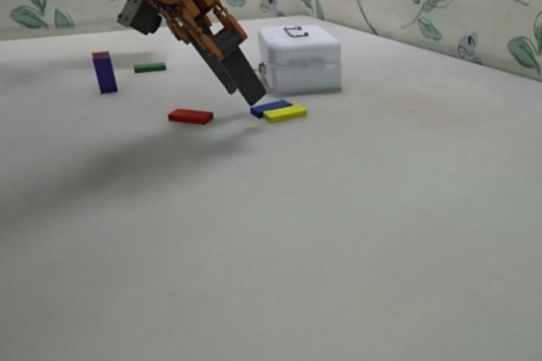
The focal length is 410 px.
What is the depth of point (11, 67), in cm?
59.8
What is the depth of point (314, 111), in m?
0.457
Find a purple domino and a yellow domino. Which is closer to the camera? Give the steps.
Purple domino: at (101, 64), depth: about 48.7 cm
Yellow domino: at (271, 118), depth: about 42.1 cm
Comparison: 42.1 < 48.7
Closer: yellow domino
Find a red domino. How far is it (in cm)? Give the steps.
Location: (174, 116)
Endpoints: (167, 113), (212, 118)
Apparent size = sqrt((212 - 167)^2 + (118 - 113)^2) = 45 px
True size: about 4.6 cm
Depth = focal length * true size / apparent size = 410 * 4.6 / 45 = 41.9 cm
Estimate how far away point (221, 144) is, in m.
0.380
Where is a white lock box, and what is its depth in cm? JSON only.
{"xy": [288, 61], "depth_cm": 48.8}
